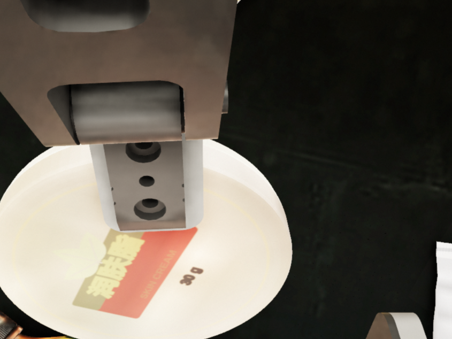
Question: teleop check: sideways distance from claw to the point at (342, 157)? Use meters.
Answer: right by 0.093 meters

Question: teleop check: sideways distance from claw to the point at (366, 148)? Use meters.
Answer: right by 0.106 meters

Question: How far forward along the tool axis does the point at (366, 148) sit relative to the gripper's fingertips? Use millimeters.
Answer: 169 millimeters

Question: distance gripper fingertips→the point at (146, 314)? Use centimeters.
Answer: 4.0 centimeters

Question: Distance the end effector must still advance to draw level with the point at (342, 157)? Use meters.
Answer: 0.166 meters

